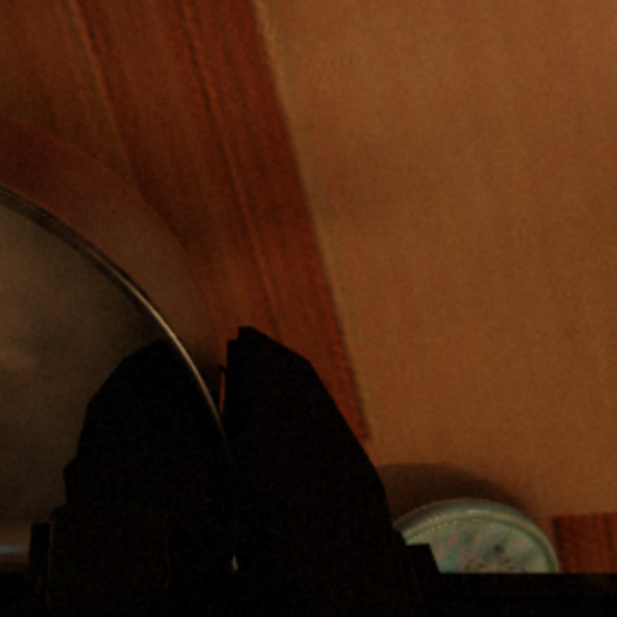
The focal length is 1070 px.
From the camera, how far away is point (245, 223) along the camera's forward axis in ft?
0.63

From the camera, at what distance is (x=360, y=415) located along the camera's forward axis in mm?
213

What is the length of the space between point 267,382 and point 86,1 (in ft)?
0.24

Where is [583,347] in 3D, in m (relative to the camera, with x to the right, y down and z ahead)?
(0.048, 0.006, 0.201)

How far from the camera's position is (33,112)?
0.18 meters

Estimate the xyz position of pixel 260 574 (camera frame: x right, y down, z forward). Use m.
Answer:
(-0.006, 0.029, 0.125)

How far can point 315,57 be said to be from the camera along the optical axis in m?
0.17

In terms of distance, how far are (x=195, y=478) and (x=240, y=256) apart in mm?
72

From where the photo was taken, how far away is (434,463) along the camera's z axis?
21.8 centimetres

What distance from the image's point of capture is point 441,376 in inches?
8.15

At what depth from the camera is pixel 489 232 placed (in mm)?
190

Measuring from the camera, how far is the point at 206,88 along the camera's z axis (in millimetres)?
179

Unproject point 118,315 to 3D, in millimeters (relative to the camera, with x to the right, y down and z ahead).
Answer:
(-29, 1, 163)

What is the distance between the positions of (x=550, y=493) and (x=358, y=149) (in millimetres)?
81

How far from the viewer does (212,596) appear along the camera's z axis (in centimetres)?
12.6
